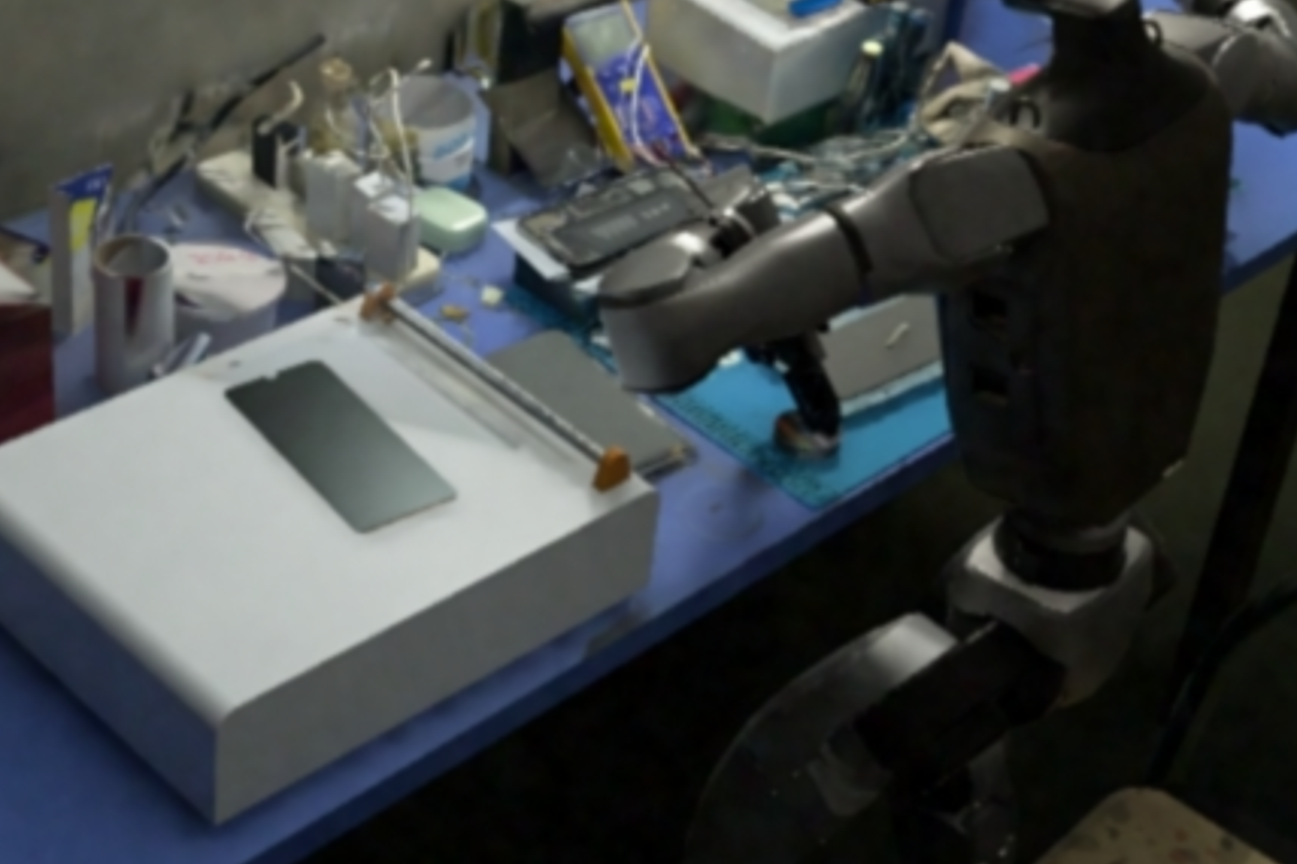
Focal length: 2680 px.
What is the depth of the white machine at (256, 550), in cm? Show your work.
Real span ≈ 33.9 cm
Endpoints: (48, 666), (532, 398)
Apparent span = √((532 − 48)² + (666 − 398)²) = 553 px
Distance = focal length × real span ÷ apparent span = 2680 × 33.9 ÷ 553 = 164.3 cm
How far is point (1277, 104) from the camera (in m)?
1.888
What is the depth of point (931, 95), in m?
2.325
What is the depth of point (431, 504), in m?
1.630
